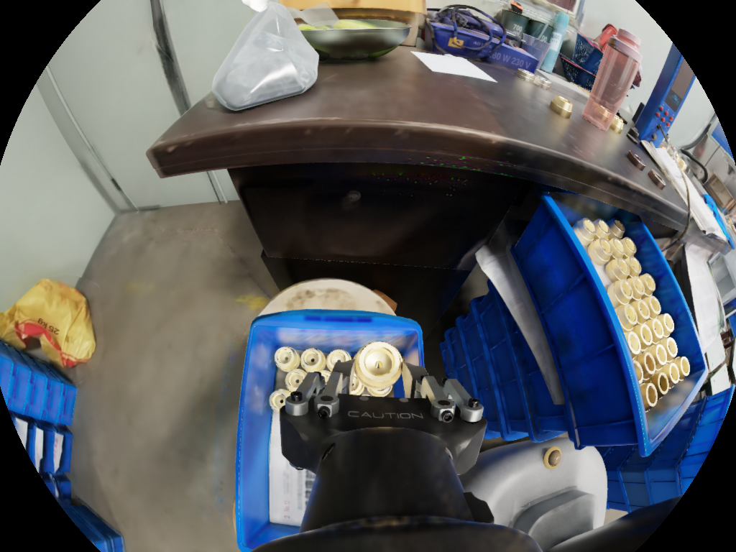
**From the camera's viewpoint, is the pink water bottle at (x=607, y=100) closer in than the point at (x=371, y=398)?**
No

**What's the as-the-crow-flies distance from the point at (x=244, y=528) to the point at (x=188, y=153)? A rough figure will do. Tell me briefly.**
Just about 18 inches.

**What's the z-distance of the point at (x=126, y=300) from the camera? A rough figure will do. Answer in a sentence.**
I'd say 35 inches.

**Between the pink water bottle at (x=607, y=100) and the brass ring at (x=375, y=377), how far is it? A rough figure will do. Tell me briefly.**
22 inches

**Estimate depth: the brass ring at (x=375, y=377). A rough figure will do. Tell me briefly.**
8 inches, roughly.

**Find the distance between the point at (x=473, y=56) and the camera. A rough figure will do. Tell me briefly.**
17 inches from the camera.

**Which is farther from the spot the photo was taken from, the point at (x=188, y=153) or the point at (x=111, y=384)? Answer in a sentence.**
The point at (x=111, y=384) is further away.

